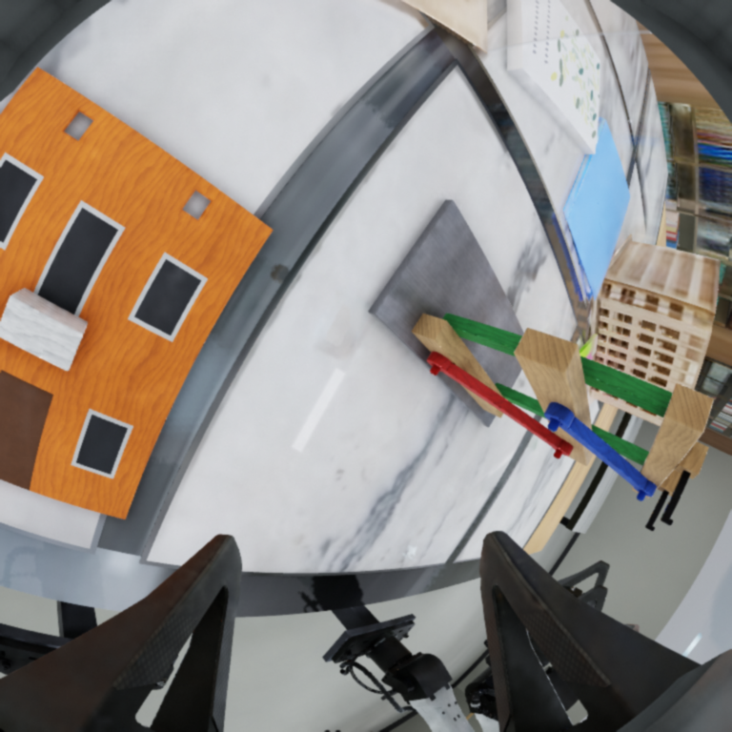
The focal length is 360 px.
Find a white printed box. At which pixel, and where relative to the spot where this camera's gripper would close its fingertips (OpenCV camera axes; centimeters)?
[560,64], offset (26.6, -46.1, 21.8)

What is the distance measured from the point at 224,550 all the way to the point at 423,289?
0.863 ft

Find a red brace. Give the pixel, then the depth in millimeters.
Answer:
[457,376], 316 millimeters

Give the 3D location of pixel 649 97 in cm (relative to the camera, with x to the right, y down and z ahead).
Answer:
(98.1, -92.8, 70.0)

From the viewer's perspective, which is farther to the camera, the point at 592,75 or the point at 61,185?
the point at 592,75

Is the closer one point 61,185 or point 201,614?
point 201,614

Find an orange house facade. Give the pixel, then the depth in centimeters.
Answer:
(91, 254), 14.7 centimeters

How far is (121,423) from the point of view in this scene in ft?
0.611

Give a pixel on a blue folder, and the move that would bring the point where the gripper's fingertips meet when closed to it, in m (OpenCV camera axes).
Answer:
(600, 229), offset (0.434, -0.304, 0.434)

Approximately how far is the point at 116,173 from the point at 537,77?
434mm

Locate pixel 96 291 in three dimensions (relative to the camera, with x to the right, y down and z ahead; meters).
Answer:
(-0.149, -0.041, 0.156)

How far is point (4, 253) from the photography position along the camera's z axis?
112 millimetres

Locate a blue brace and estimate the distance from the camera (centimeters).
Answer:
(601, 449), 22.9 centimeters

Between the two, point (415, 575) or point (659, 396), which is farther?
point (415, 575)

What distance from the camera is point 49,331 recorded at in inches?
4.90

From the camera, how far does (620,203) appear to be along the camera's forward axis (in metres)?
0.569

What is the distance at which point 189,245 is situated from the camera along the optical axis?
0.596 ft

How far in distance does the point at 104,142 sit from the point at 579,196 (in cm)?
58.3

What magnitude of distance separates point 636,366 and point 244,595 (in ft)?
2.704

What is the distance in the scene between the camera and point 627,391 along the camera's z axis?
18.5 cm

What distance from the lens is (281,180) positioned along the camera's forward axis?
0.674 ft

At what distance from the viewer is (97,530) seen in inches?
7.61
